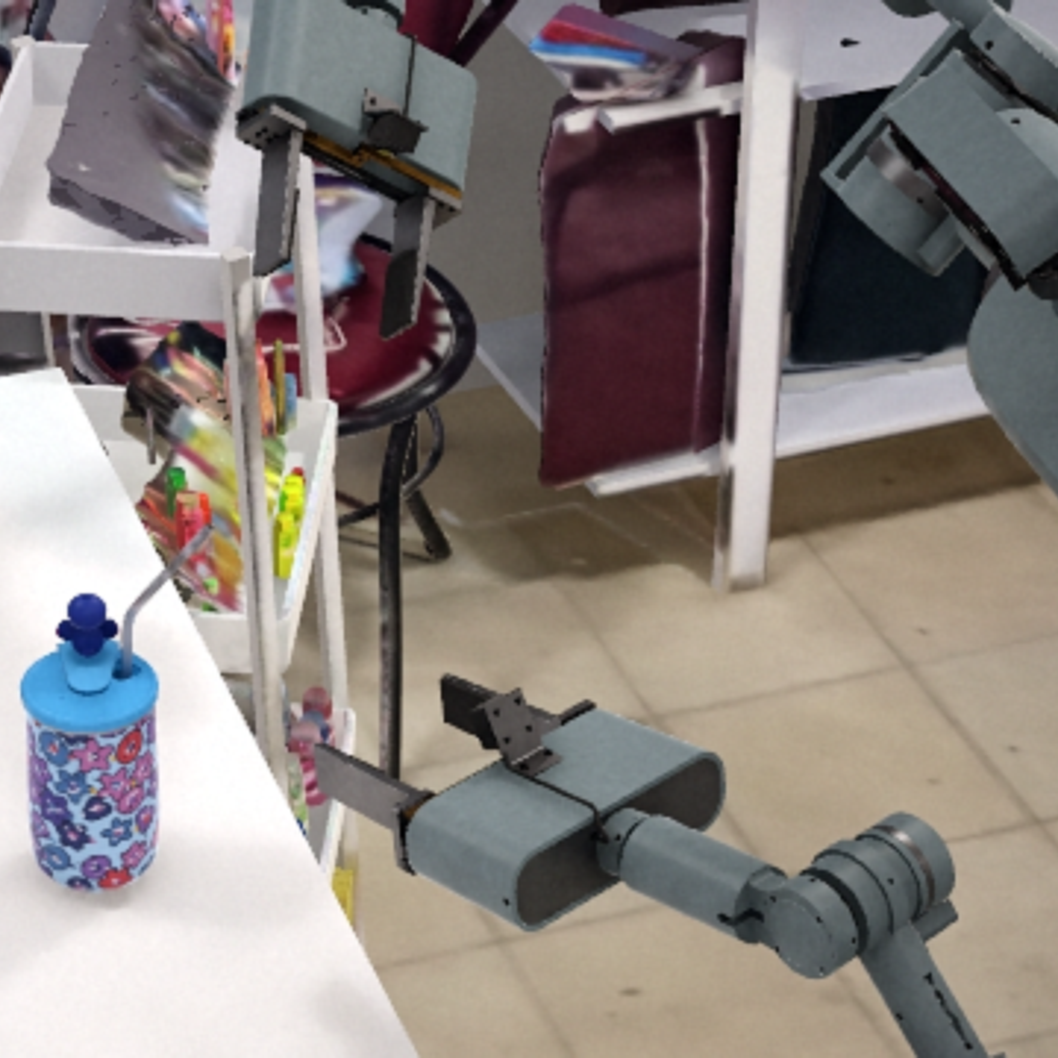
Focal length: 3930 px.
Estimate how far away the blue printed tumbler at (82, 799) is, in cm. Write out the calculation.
Physical size ≈ 7.6 cm
Edges: (26, 799), (158, 799)
Apparent size = 158 - 26 = 132 px
Depth = focal length × physical size / apparent size = 3930 × 7.6 / 132 = 226.3 cm
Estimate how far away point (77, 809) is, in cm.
224.5
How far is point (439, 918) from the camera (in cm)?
388.8
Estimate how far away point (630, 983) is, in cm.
380.1
